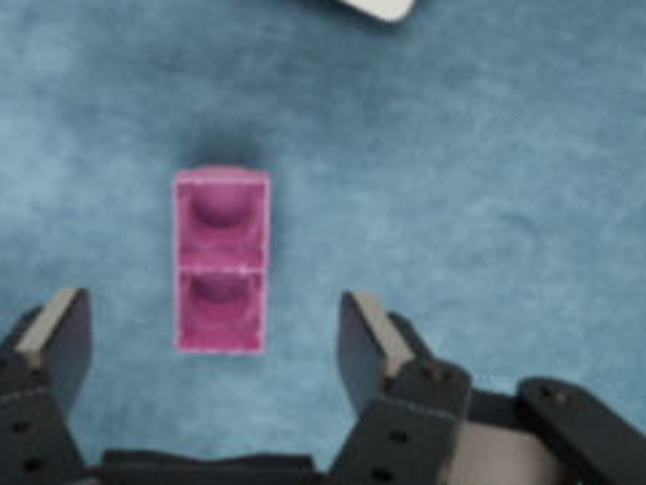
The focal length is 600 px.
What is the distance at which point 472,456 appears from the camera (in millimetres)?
111

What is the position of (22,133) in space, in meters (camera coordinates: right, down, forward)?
(-0.114, -0.042, 0.212)

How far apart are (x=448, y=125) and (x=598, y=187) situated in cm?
6.3

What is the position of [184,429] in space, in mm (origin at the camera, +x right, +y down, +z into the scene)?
(-61, 82, 257)

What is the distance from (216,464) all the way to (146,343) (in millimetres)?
169

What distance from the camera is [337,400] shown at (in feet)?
0.87

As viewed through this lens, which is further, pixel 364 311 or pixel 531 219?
pixel 531 219

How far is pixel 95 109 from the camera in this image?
21.4 centimetres

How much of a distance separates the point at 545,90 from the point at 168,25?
0.14 metres

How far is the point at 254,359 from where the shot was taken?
0.25m

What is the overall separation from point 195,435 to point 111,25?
0.565 feet

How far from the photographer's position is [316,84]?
22.6 cm

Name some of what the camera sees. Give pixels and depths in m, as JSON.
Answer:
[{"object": "purple holder", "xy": [203, 297], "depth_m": 0.240}]

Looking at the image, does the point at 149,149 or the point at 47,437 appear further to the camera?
the point at 149,149

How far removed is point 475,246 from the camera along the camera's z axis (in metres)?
0.25

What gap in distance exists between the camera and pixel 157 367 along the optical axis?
247 millimetres

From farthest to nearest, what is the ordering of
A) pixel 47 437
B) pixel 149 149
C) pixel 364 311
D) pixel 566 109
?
pixel 566 109 > pixel 149 149 > pixel 364 311 > pixel 47 437

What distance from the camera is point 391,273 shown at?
0.827 feet
